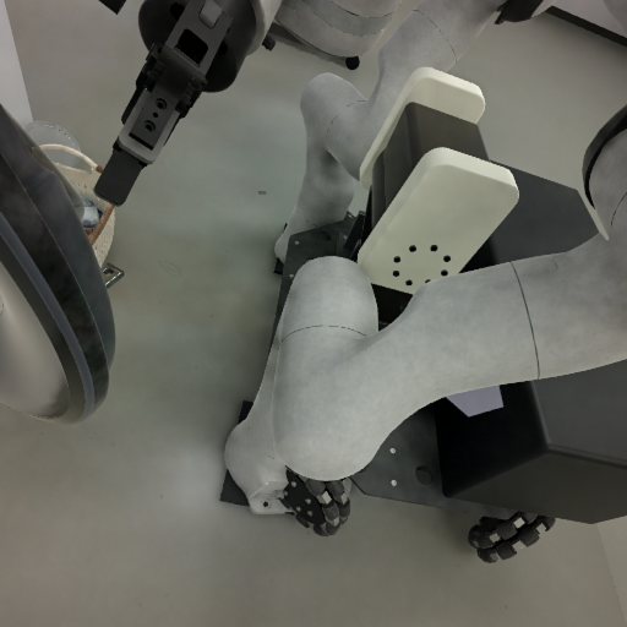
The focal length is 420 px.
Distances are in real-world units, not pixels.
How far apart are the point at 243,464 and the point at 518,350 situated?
1.461 ft

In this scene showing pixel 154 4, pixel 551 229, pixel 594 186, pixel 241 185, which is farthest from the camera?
pixel 241 185

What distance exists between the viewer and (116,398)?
0.69 meters

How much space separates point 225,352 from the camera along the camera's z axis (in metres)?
0.81

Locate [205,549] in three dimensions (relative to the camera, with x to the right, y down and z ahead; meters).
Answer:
(-0.158, 0.343, 0.605)

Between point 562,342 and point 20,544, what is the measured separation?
686mm

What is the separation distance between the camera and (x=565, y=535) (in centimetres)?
78.2

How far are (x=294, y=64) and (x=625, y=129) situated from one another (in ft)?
5.28

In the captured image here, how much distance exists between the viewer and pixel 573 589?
727mm

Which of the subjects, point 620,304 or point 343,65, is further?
point 343,65

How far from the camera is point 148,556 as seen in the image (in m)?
0.58

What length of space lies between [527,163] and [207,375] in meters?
1.63

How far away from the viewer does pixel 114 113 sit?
1.14 m

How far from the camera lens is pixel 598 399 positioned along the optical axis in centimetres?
48.4

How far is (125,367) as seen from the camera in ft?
2.39

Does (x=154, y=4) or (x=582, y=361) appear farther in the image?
(x=582, y=361)

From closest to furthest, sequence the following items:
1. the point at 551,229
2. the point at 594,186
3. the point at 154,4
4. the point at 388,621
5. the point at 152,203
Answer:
the point at 154,4 → the point at 594,186 → the point at 388,621 → the point at 551,229 → the point at 152,203

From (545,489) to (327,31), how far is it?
0.56m

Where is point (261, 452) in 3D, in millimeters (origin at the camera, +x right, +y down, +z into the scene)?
(-71, 191, 570)

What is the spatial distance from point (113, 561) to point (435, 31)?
911mm

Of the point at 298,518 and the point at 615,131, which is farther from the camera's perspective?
the point at 298,518

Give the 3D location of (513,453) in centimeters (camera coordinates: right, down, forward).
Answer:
(22.3, 15.6, 46.4)

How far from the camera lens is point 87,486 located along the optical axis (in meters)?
0.61
